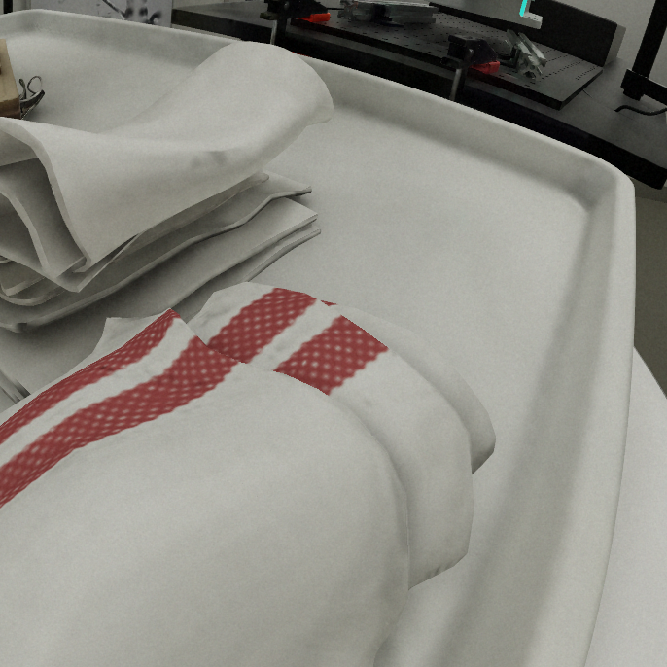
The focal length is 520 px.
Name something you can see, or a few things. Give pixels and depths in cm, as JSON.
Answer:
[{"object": "white towel", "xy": [124, 207], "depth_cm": 10.9}]

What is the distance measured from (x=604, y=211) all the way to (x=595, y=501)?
0.644 ft

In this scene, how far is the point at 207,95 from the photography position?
0.17 meters

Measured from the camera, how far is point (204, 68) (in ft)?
0.59

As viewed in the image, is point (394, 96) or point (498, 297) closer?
point (498, 297)

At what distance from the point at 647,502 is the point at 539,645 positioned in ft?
0.29

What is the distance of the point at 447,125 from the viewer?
0.31m

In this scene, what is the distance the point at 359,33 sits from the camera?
46.9cm

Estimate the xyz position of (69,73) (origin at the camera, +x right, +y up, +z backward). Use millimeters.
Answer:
(-218, 204, -344)

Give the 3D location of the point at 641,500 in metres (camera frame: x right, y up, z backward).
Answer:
(0.096, -0.055, -0.138)

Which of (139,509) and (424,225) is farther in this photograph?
(424,225)

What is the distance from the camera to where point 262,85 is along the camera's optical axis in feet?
0.56

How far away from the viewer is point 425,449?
2.92 inches

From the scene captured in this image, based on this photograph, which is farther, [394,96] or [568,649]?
[394,96]

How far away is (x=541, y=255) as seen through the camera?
9.05 inches

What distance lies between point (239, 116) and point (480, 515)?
0.14 metres

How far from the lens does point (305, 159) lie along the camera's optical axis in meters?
0.27
